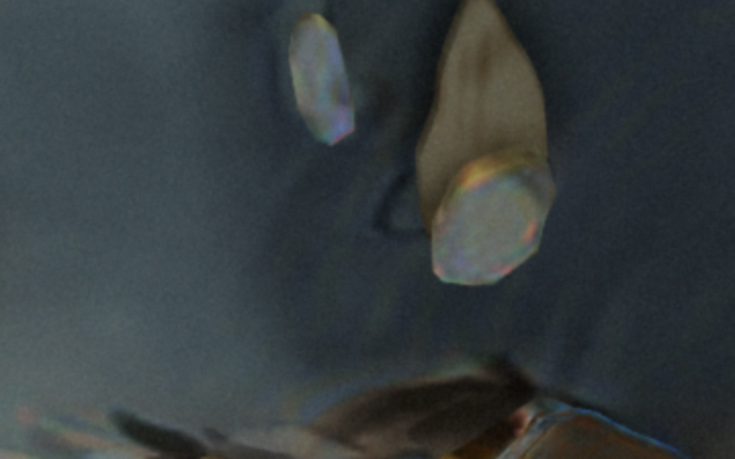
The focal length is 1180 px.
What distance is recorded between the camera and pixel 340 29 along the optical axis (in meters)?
0.140

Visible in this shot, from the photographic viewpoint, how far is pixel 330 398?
17.9 centimetres

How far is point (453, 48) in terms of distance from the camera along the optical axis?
13.8 cm

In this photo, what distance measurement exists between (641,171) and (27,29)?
0.256ft

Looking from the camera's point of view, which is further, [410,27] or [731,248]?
[731,248]

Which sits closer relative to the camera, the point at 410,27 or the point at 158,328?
the point at 410,27

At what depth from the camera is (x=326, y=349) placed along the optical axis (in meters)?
0.172

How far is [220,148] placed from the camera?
150mm

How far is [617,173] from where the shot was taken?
154mm

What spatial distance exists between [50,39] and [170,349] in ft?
0.168

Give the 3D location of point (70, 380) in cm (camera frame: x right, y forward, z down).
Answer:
(-4.4, 17.5, 2.2)

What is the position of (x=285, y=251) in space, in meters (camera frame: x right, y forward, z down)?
(-0.011, 0.161, 0.003)

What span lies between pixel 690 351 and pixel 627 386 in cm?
1.1

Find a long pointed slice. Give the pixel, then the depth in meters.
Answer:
[480, 52], 0.139 meters

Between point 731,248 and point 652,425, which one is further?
point 652,425

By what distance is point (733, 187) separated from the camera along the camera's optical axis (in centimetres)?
15.6

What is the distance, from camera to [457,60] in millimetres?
139
